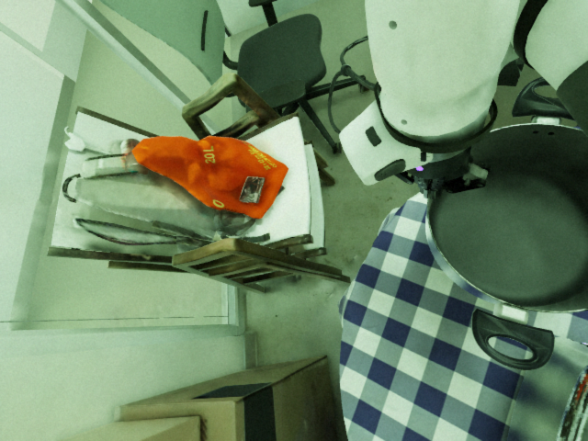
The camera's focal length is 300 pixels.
- Ranking the orange bag located at (x=243, y=176) and pixel (x=344, y=184) by distance from the camera, which comes out farther?
= pixel (x=344, y=184)
- How far away does the rucksack located at (x=164, y=195) sit from the point where this was shot, in millimeters?
= 910
- How much distance separates the camera from pixel (x=454, y=363), in millimeters?
= 520
- Find the distance between the wooden armchair located at (x=224, y=272) and the camera. Measure in millimeters.
= 919
- Which is closer: pixel (x=398, y=282), pixel (x=586, y=408)?
= pixel (x=586, y=408)
